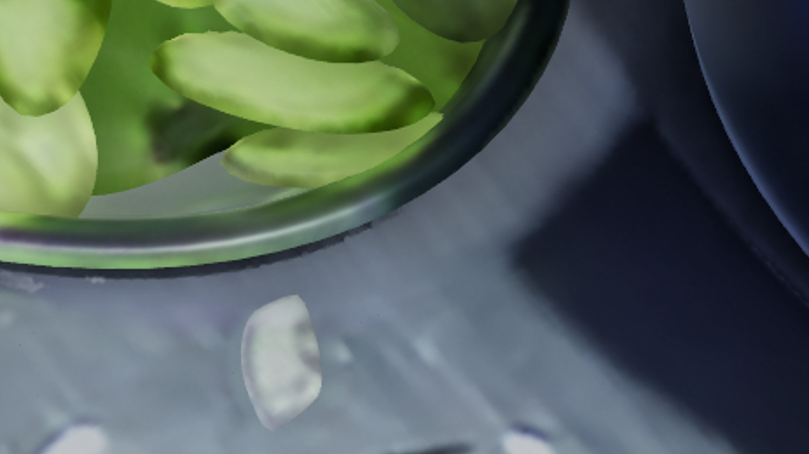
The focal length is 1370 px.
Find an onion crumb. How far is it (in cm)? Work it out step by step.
Position in the image: (285, 329)
Opposite edges: (266, 303), (294, 417)
Size in the image = √((294 - 266)² + (417 - 303)²) = 117 px
Actual size ≈ 1.6 cm
Distance = focal length · actual size / size in the image = 1370 · 1.6 / 117 = 18.7 cm
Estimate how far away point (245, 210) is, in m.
0.163
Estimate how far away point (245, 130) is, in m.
0.173
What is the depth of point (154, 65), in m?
0.164
